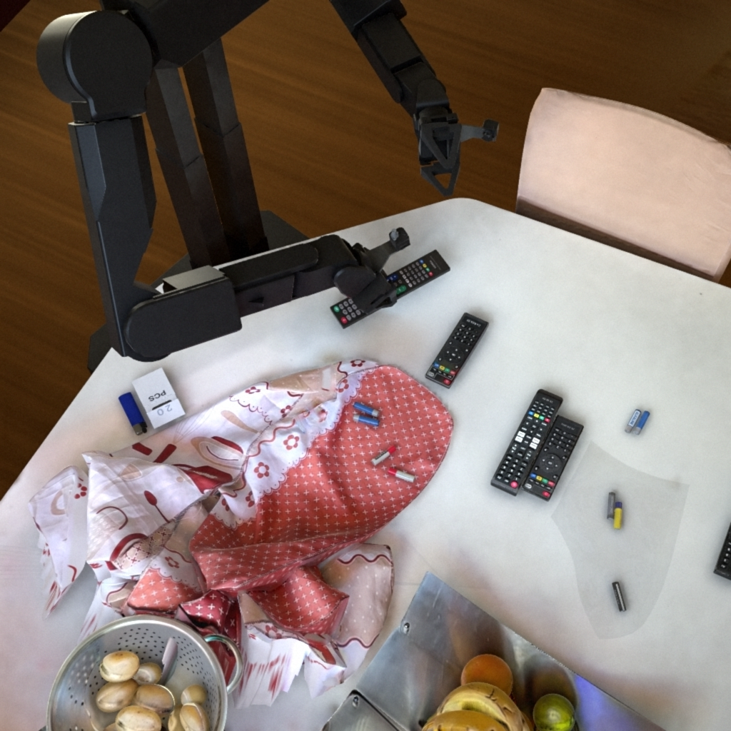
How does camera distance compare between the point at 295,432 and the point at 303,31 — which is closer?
the point at 295,432

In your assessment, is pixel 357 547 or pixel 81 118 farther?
pixel 357 547

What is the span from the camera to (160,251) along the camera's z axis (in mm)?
2809

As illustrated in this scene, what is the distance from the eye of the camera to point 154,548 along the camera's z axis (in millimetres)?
1432

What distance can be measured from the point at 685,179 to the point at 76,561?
1.122 meters

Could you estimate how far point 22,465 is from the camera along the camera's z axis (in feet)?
8.170

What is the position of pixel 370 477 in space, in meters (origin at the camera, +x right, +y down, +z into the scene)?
(0.008, 0.176, 1.586)

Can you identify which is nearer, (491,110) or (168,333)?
(168,333)

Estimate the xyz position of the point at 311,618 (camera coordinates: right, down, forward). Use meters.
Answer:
(-0.073, 0.343, 1.367)

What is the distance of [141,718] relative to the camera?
1.308m

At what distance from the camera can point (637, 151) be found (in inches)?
65.01

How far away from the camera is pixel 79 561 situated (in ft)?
4.787

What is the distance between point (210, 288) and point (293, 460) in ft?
1.075

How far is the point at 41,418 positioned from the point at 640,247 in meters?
1.551

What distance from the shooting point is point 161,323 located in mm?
1412

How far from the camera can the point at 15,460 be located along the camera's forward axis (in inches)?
98.32

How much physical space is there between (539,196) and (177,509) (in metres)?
0.851

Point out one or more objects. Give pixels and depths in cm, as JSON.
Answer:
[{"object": "long black remote", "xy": [420, 270], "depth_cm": 174.0}, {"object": "short black remote", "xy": [462, 338], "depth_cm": 168.8}, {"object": "clear plastic bag", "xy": [618, 559], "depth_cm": 149.4}, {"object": "potato", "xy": [113, 692], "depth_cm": 135.2}, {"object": "lime", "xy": [549, 719], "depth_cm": 133.3}]
